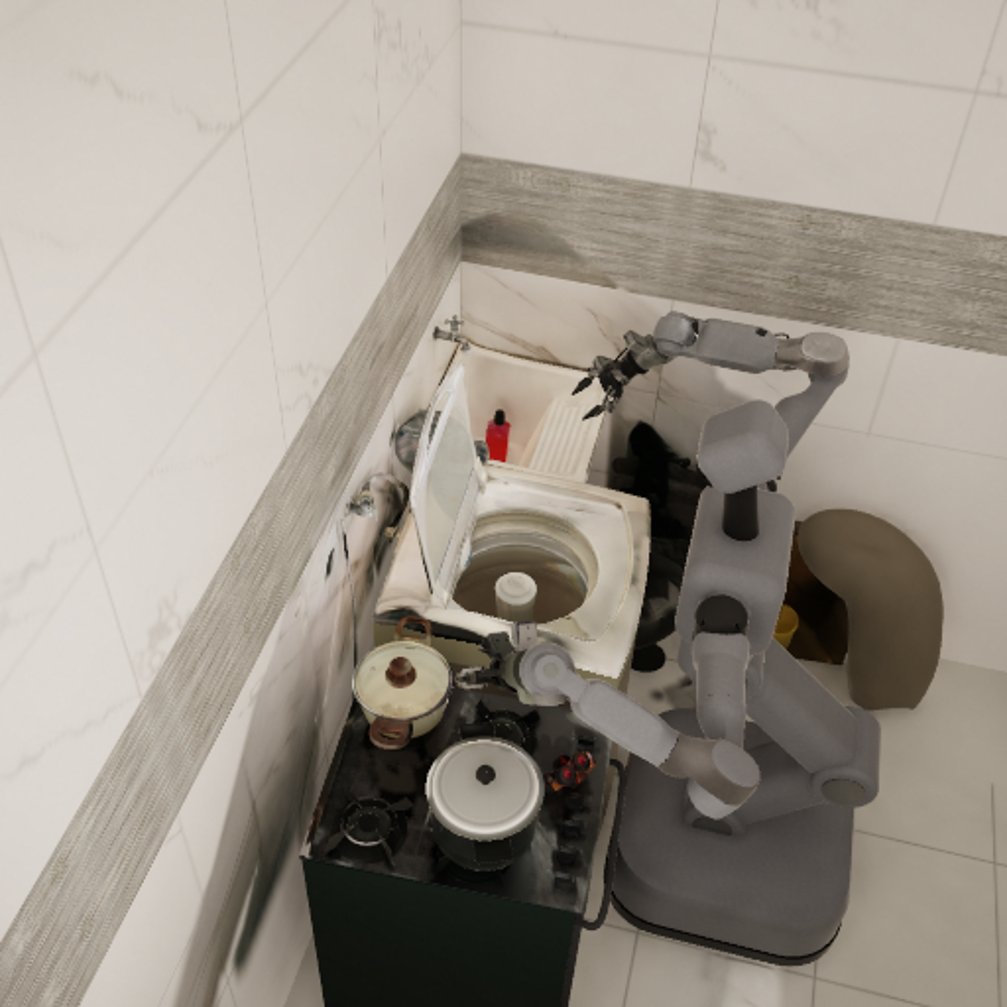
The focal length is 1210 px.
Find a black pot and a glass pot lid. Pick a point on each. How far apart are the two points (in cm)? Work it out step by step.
Black pot: pixel (518, 842), depth ≈ 224.5 cm
Glass pot lid: pixel (415, 687), depth ≈ 245.6 cm
Difference in the image plane ≈ 32.9 cm
Depth difference = 245.6 - 224.5 = 21.1 cm
Distance = √(difference in the image plane² + depth difference²) = √(32.9² + 21.1²) = 39.1 cm
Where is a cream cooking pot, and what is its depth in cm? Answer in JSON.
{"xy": [427, 722], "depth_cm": 246.1}
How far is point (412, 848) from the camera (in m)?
2.37
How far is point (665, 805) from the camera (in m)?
3.06
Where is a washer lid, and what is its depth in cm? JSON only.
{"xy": [447, 463], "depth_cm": 270.0}
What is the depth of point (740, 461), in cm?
220.8
